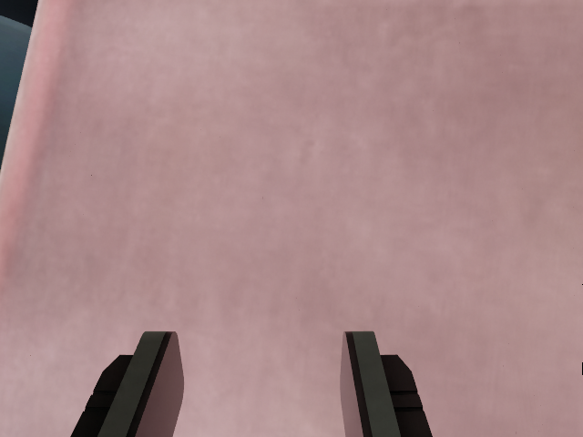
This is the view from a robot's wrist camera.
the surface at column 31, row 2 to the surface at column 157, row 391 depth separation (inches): 15.8
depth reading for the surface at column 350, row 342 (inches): 4.1
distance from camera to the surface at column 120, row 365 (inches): 4.0
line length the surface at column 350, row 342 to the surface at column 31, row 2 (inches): 21.8
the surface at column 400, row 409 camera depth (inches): 3.6
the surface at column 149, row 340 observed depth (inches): 4.1
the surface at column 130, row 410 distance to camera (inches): 3.4
